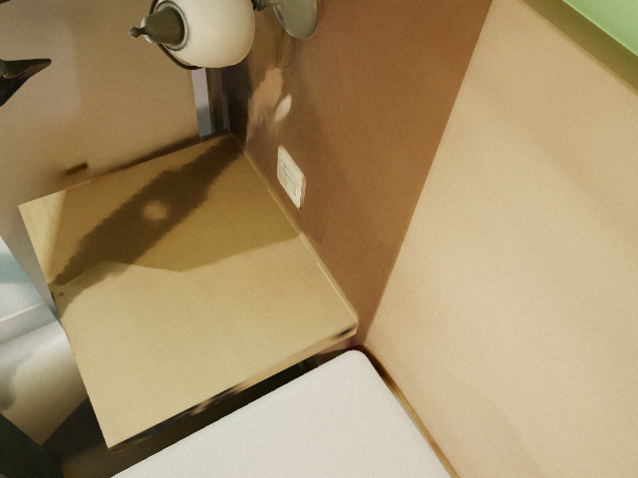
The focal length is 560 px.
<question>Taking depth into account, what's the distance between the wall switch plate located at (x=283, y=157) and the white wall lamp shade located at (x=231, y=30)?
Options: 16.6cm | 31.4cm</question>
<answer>31.4cm</answer>
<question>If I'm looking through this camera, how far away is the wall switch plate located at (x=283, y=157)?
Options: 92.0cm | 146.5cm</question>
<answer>92.0cm</answer>
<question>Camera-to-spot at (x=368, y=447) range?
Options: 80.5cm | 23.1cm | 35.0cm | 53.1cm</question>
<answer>80.5cm</answer>
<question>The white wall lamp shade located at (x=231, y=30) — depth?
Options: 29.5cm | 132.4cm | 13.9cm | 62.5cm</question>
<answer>62.5cm</answer>
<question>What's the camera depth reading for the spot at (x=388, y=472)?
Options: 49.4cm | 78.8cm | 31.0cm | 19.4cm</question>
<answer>78.8cm</answer>
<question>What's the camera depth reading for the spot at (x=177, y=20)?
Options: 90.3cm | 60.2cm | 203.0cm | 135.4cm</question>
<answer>60.2cm</answer>
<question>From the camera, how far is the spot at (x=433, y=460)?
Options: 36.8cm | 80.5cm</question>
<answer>80.5cm</answer>
